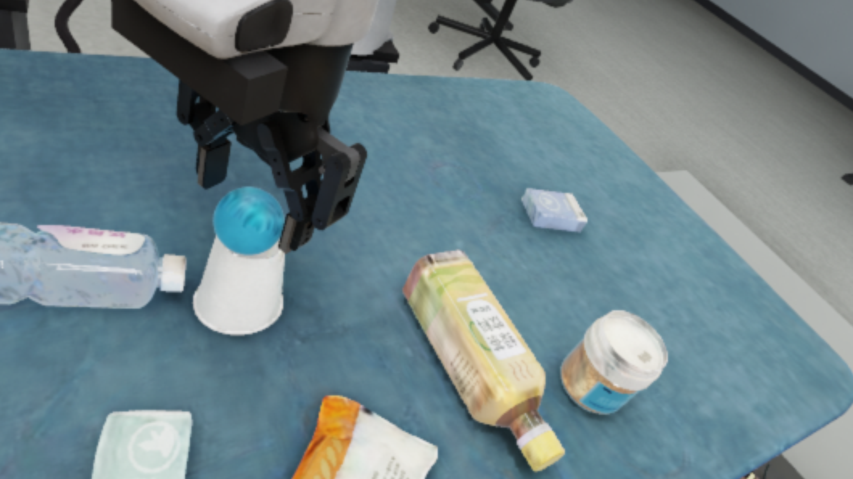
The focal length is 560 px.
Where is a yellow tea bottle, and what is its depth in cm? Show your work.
Location: (509, 386)
Edges: (421, 257), (535, 437)
Size in pixels = sqrt((535 - 421)^2 + (437 - 257)^2) = 213 px
Real size: about 18.3 cm
Depth = focal length * real size / size in pixels = 560 * 18.3 / 213 = 48.1 cm
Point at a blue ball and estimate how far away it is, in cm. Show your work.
Location: (259, 216)
Edges: (223, 196), (273, 245)
Size in pixels = sqrt((273 - 223)^2 + (245 - 196)^2) = 70 px
Real size: about 5.0 cm
Depth = focal length * real size / size in pixels = 560 * 5.0 / 70 = 40.0 cm
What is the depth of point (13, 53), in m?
0.62
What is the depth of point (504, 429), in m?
0.49
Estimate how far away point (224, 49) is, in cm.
24.4
